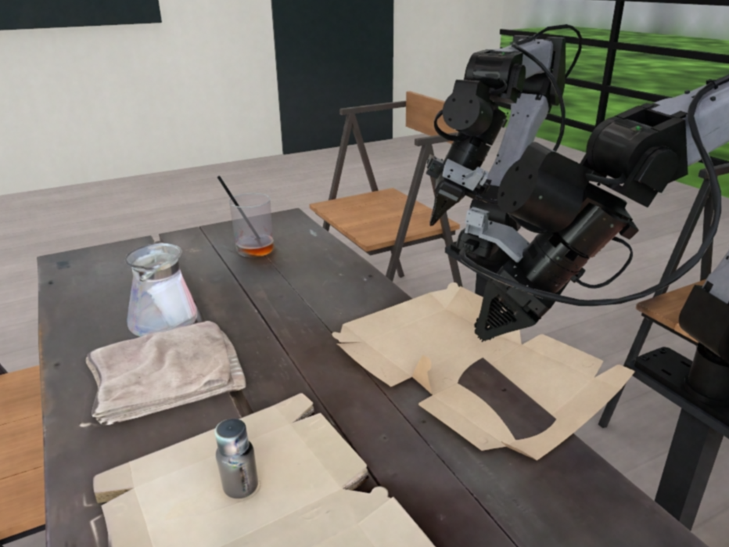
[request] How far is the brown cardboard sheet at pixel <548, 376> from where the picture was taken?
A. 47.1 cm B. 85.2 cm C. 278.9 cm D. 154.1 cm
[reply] B
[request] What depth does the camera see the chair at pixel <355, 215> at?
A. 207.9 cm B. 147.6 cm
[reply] A
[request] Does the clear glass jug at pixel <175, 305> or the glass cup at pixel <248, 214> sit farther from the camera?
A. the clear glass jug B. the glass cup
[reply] B
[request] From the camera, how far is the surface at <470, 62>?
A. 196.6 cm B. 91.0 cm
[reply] B
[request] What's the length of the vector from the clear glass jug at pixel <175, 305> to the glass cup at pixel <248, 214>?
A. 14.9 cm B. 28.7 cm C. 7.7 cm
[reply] B
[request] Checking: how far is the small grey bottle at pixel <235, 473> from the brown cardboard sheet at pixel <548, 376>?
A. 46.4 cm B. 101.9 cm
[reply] A
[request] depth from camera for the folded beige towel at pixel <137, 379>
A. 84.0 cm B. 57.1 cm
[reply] A
